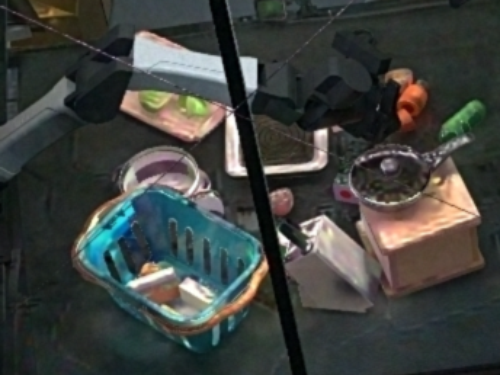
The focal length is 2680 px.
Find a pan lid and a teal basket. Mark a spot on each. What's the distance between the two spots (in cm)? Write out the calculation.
Pan lid: pixel (387, 157), depth ≈ 380.3 cm
Teal basket: pixel (176, 207), depth ≈ 386.3 cm
Gap across the image ≈ 31.2 cm
Depth gap = 386.3 - 380.3 = 6.0 cm
Straight-line distance = √(gap across the image² + depth gap²) = √(31.2² + 6.0²) = 31.8 cm
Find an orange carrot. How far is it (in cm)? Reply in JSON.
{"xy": [414, 103], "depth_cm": 404.9}
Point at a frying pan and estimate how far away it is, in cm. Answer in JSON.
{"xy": [464, 140], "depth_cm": 385.4}
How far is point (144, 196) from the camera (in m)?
3.872
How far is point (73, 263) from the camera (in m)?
3.805
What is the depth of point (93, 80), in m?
3.736
